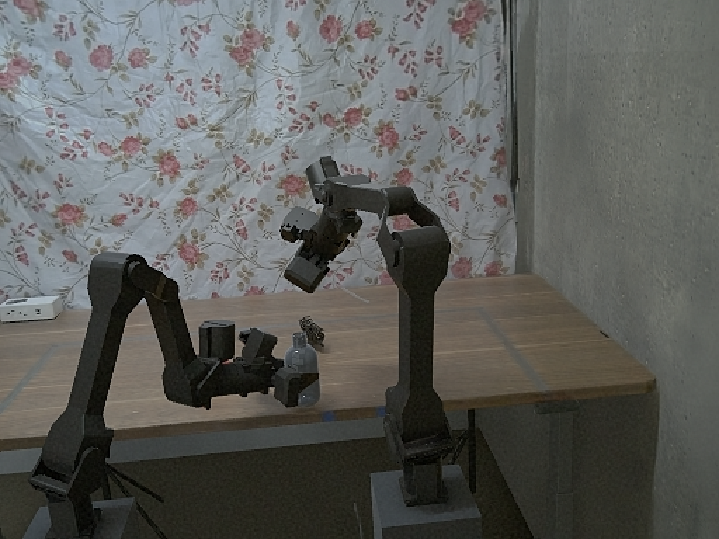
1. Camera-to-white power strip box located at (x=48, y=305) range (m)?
Roughly 1.9 m.
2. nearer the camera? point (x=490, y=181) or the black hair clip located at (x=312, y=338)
The black hair clip located at (x=312, y=338), I think.
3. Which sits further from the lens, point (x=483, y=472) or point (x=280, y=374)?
Farther: point (x=483, y=472)
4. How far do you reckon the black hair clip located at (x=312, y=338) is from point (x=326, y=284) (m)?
Looks like 0.5 m.
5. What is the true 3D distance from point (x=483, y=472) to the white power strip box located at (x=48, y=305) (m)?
Estimated: 1.6 m.
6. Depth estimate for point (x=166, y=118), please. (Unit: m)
Looks like 1.9 m.
